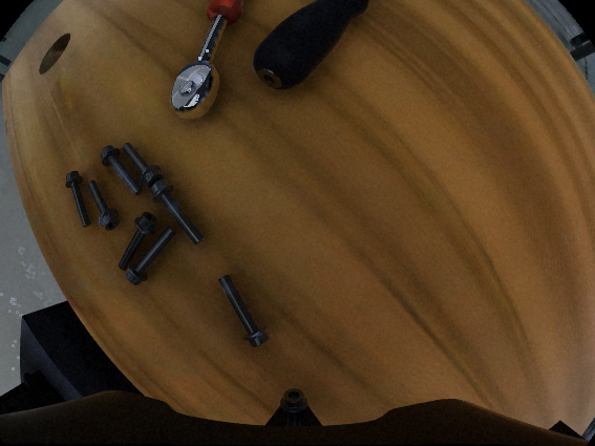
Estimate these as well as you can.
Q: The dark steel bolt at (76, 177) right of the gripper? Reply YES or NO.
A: NO
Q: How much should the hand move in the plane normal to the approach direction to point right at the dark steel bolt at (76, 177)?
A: left 5.2 in, up 4.9 in
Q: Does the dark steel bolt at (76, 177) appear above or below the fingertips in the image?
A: above
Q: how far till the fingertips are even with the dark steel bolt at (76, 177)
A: 0.2 in
